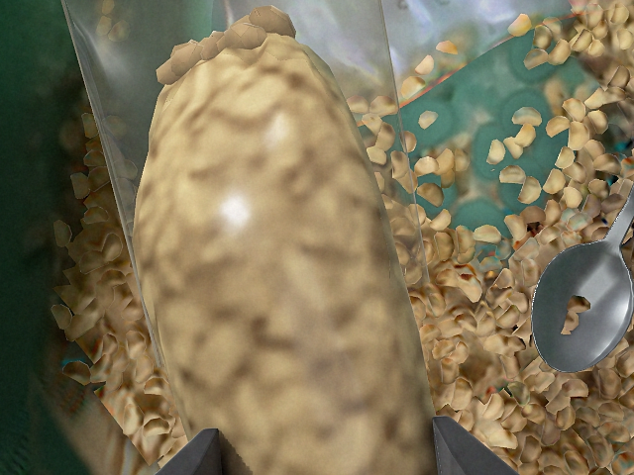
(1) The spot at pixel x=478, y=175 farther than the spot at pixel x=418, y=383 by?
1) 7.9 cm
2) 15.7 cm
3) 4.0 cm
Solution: 2)
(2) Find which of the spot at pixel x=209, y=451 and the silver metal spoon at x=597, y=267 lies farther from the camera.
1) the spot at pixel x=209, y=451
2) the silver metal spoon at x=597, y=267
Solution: 2)
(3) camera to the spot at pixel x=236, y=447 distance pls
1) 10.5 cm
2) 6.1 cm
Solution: 1)
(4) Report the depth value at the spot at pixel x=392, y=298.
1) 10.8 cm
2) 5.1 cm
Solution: 1)
